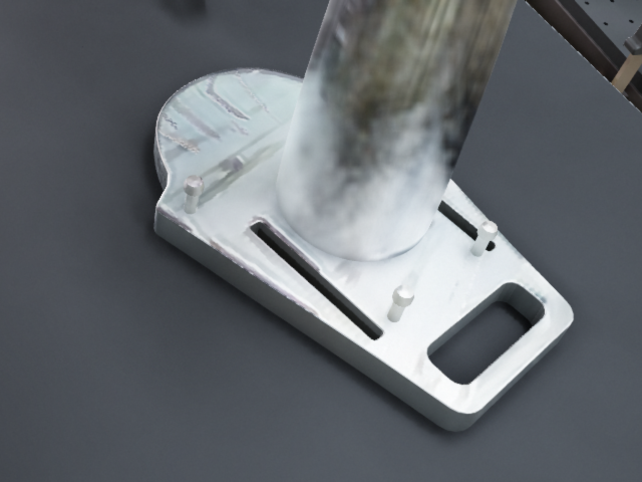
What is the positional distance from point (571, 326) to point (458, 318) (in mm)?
86

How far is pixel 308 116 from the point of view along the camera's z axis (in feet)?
1.573

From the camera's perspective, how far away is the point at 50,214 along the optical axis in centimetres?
52.7

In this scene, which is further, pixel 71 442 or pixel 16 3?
pixel 16 3

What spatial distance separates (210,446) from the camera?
453mm

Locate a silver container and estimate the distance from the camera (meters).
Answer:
[340, 158], 0.473 meters

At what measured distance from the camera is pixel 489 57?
0.438m

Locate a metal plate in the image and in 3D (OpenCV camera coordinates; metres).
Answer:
(210, 196), at (-0.065, -0.026, 0.535)

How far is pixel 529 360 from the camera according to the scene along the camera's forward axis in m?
0.506

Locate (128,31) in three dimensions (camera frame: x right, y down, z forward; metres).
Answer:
(-0.136, -0.148, 0.649)

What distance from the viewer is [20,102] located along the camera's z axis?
580 millimetres

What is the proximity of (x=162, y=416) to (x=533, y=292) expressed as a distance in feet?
0.750

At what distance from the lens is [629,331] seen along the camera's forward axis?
0.564 meters

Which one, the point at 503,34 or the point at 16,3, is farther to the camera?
the point at 16,3

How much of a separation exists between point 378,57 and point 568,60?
0.370 m

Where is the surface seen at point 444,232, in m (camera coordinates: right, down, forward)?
(0.076, -0.005, 0.558)

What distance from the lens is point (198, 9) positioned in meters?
0.683

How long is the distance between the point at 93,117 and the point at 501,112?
0.296 metres

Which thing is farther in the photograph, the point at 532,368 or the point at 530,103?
the point at 530,103
